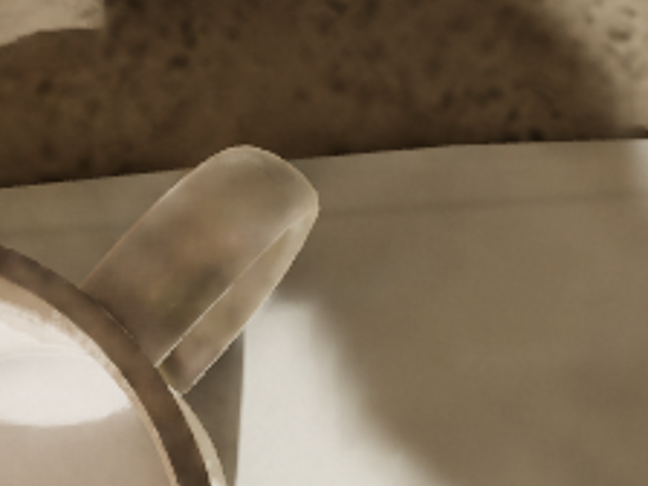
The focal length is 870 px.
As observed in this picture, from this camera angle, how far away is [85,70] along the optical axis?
0.746 feet

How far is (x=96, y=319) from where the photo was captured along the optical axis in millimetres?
106

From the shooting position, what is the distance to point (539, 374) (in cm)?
20.9

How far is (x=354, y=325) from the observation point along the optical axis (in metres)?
0.21

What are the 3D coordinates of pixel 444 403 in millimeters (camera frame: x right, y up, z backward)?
(28, -37, -206)

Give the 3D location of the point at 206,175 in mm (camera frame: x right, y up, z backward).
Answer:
(-16, 9, -121)

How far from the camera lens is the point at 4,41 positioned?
0.23m

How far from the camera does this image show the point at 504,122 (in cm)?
23.2

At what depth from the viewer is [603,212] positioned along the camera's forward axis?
219 mm

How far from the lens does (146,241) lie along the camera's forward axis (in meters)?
0.12

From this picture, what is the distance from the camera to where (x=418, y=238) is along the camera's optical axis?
8.45 inches

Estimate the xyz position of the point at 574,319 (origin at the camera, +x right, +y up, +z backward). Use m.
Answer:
(0.059, -0.018, -0.213)
